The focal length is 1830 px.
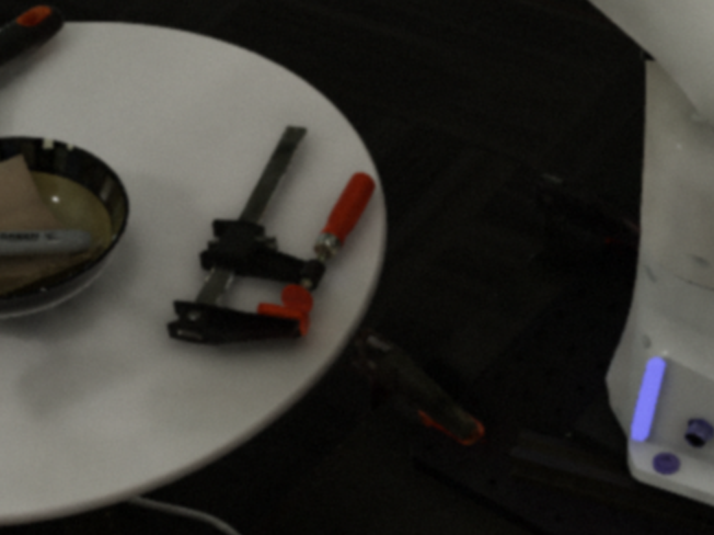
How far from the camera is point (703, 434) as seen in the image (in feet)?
3.630

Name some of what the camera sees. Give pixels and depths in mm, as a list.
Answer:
- green marker [67,245]: 1462 mm

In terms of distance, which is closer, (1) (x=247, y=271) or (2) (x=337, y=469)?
(2) (x=337, y=469)

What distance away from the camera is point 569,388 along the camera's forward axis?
1243 mm

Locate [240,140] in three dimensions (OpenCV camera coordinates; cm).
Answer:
(-10.2, -11.1, 160.1)

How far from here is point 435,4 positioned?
298.2 centimetres

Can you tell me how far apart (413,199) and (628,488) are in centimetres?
150.9

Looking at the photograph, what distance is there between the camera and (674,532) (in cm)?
115.0

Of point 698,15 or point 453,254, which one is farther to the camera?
point 453,254

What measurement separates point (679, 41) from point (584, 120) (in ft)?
6.113

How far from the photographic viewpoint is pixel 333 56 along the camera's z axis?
2902mm

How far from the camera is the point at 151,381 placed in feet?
4.577

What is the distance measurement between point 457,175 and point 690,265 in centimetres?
161.9

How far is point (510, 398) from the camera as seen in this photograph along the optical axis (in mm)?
1240

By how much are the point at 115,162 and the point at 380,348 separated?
44.1cm

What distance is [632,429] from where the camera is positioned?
1.148 metres

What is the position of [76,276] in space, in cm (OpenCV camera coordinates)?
(-21.3, 0.7, 139.0)

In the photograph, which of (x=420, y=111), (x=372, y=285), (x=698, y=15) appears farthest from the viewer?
(x=420, y=111)
